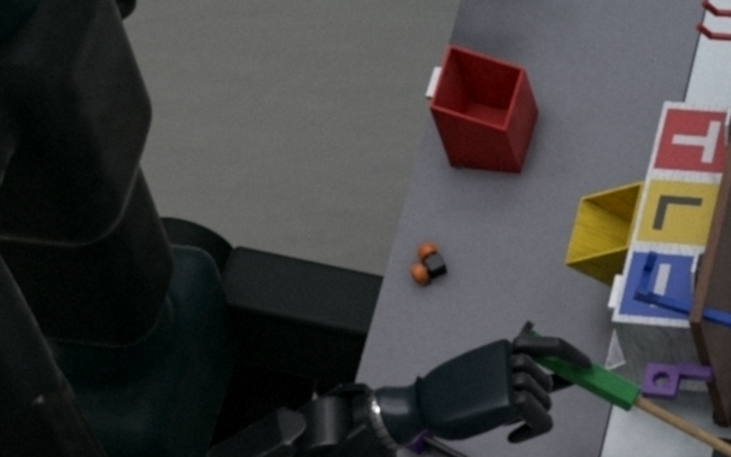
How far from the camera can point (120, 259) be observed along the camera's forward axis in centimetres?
362.6

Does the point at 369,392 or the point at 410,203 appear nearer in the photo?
the point at 369,392

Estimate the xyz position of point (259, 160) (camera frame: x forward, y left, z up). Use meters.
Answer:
(4.758, 0.126, 0.081)

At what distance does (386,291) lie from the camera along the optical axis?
3.694 m

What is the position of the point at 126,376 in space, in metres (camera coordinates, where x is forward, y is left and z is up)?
(3.786, 0.228, -0.141)

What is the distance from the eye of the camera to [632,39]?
12.452ft

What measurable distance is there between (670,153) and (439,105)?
0.873 feet

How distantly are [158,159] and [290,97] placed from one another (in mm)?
175

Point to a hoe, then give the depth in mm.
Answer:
(607,386), 3411 mm

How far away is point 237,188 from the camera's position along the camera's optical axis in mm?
4743

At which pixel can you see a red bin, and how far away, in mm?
[468,105], 3780 mm

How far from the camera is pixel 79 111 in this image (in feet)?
11.194

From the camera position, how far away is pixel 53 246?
3.595 m

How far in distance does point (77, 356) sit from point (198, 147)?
3.470ft

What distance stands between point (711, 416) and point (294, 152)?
4.273ft

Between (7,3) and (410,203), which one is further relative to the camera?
(410,203)

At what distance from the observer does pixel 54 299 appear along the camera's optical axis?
3.677 metres

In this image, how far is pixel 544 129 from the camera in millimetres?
3758
